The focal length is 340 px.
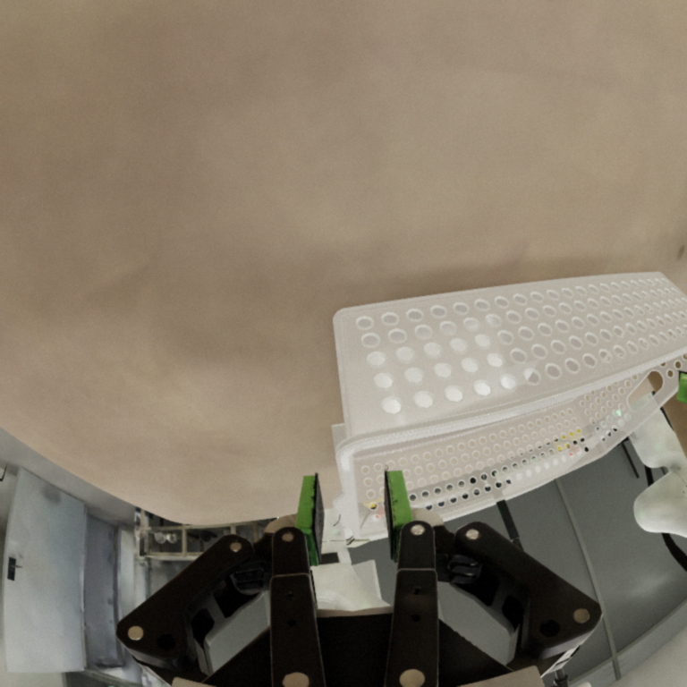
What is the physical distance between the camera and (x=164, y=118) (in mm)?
82

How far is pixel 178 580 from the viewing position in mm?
78

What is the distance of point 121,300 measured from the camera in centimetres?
13.1

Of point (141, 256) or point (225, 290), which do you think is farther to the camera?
point (225, 290)

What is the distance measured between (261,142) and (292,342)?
4.00 inches

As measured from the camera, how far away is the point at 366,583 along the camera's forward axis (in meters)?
0.83

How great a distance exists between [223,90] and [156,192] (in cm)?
4.4

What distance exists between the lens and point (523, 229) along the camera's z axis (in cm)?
14.3

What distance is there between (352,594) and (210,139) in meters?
0.64

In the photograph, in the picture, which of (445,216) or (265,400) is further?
(265,400)

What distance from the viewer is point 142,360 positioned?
0.532 ft

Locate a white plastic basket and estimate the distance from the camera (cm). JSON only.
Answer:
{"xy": [485, 360], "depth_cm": 13.0}

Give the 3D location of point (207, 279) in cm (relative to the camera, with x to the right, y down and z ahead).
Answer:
(-5.8, -2.7, 13.5)

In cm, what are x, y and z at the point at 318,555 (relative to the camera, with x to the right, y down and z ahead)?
(-1.0, 8.4, 11.4)

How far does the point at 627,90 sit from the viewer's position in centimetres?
8.4

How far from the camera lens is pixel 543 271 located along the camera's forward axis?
166 millimetres

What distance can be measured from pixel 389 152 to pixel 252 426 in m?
0.20
